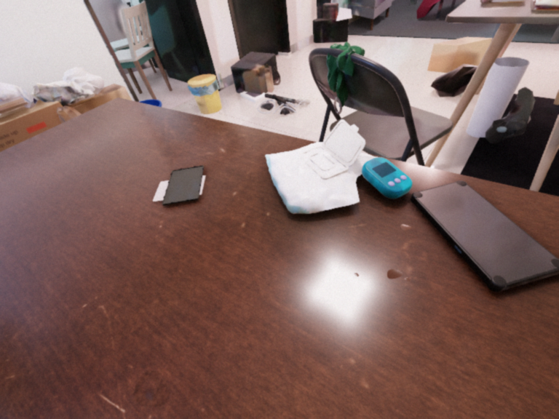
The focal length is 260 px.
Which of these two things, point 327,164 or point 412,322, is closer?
point 412,322

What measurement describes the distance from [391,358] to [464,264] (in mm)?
144

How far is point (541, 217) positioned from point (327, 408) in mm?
351

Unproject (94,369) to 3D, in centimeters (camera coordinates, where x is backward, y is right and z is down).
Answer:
(-27.2, -19.1, 16.6)

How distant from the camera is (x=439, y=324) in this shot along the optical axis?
263 millimetres

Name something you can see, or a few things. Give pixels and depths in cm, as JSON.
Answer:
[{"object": "blue timer", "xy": [397, 185], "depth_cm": 37.3}, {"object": "white package", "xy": [323, 189], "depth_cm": 38.5}, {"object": "dark rectangular slab", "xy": [189, 182], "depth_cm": 47.5}, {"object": "folding chair", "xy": [381, 132], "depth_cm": 106.1}]

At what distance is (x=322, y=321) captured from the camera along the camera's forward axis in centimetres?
27.9

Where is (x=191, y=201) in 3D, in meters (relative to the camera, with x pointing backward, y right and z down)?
(-0.445, -0.148, -0.014)

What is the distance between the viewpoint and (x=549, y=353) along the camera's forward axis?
0.235 metres

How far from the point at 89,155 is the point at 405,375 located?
2.346 feet

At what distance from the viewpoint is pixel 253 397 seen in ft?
0.783

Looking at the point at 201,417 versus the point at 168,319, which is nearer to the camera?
the point at 201,417

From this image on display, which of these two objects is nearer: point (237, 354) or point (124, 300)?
point (237, 354)

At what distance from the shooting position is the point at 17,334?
31.2 centimetres

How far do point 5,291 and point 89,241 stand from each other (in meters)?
0.112

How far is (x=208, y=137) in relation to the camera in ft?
1.951

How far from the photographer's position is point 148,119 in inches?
27.89

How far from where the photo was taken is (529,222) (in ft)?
1.093
